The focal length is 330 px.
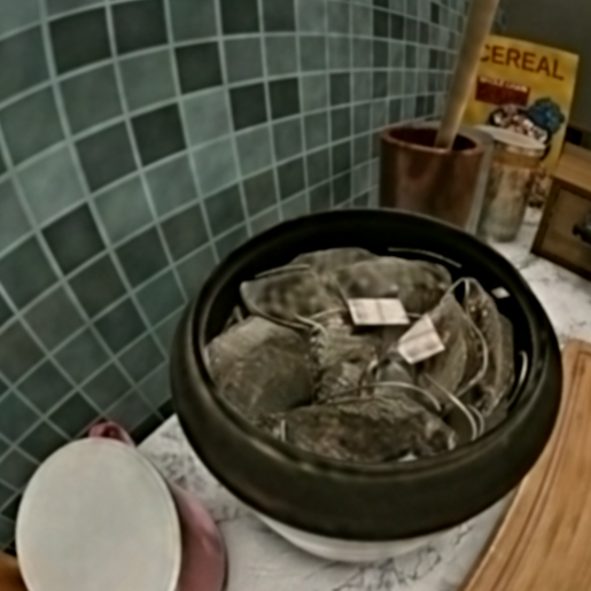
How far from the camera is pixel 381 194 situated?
10.37 inches

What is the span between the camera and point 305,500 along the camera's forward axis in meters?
0.072

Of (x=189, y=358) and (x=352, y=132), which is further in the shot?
(x=352, y=132)

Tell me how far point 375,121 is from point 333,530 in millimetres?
367

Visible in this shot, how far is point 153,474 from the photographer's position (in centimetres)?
13.6

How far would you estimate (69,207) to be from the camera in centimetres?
15.2

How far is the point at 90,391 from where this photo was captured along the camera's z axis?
0.202m

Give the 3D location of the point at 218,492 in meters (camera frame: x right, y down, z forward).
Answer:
(-0.058, 0.137, 0.199)

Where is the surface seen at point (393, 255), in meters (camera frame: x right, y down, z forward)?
(0.058, -0.025, 0.191)

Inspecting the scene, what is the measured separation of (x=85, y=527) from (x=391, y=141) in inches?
12.19

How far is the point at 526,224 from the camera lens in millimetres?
426

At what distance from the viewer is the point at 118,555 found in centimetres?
10.4

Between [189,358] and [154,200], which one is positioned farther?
[154,200]

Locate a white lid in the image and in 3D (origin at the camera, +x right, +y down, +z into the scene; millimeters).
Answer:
[130, 530], at (-82, 107, 114)

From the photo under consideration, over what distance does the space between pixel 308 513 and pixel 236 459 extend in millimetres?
24

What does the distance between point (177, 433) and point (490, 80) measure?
0.641 m

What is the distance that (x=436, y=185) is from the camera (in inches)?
8.61

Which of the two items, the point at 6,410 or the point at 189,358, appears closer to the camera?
the point at 189,358
